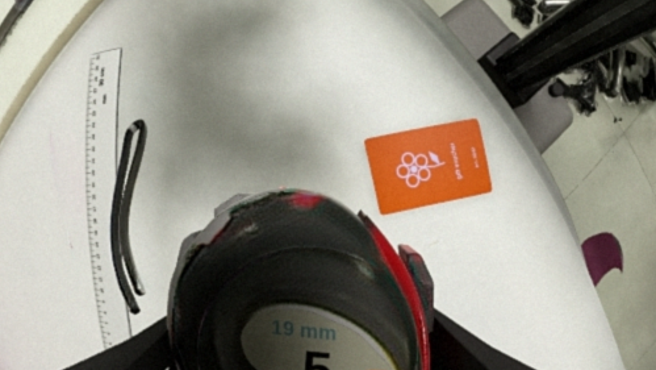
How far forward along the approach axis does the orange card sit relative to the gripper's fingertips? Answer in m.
0.149 metres more.
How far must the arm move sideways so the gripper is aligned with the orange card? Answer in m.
0.087 metres to the right, approximately.
